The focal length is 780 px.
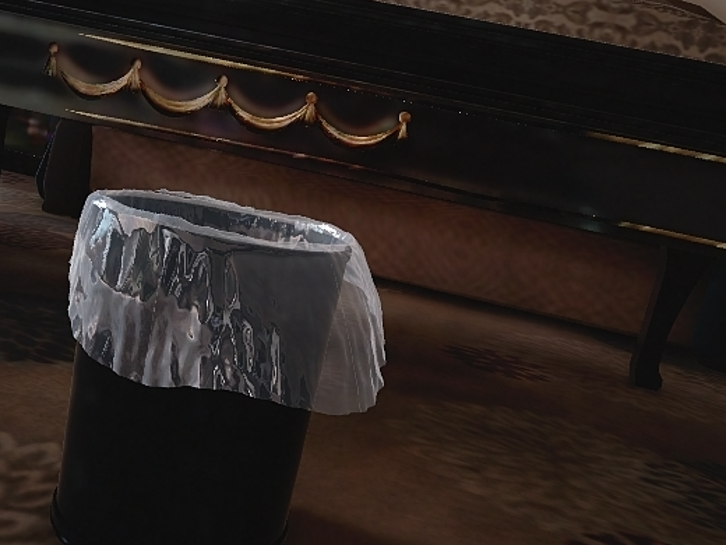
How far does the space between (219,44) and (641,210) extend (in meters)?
0.531

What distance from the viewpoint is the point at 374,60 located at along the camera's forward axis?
0.926 m

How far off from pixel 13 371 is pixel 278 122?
440 mm

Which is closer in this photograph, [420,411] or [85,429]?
[85,429]

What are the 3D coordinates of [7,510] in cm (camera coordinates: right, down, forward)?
(-28.8, 19.3, 62.4)

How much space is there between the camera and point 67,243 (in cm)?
182.9

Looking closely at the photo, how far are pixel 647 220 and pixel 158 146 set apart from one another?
62.87 inches

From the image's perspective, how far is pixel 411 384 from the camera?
1.258 metres

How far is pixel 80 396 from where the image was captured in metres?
0.586

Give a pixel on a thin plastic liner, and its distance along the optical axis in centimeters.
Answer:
(143, 271), 53.2 centimeters

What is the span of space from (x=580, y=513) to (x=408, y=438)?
0.752 ft

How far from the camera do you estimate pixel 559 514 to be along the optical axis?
0.865 meters

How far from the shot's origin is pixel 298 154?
3.094 feet

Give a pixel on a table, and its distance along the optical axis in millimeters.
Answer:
(4, 48), 981 millimeters

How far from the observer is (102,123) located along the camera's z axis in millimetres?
977

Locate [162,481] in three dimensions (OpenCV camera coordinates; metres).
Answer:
(-0.145, 0.151, 0.560)

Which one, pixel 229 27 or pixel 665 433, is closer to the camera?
pixel 229 27

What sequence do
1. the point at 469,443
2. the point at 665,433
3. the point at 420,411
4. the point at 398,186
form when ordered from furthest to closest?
the point at 665,433, the point at 420,411, the point at 469,443, the point at 398,186

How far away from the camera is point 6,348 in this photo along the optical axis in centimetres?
101.0
